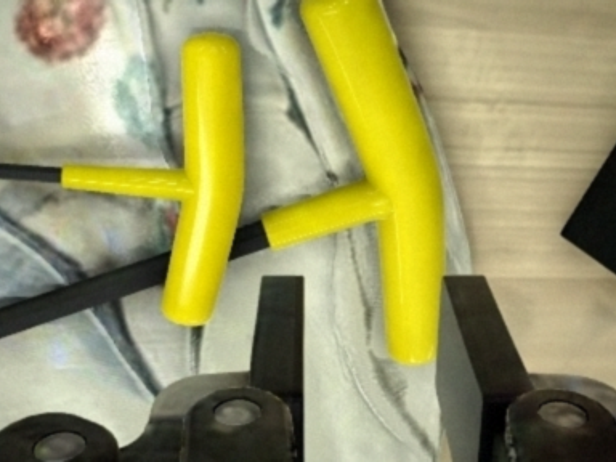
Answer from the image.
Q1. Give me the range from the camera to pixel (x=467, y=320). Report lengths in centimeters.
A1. Roughly 12.1 centimeters

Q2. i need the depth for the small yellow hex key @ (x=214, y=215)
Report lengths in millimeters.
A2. Roughly 225 millimeters

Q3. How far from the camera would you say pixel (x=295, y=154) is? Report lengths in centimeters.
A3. Roughly 23.9 centimeters

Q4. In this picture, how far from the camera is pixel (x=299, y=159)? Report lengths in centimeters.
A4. Roughly 24.0 centimeters

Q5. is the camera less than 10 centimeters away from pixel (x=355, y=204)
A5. No

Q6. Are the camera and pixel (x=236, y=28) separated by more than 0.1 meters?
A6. Yes

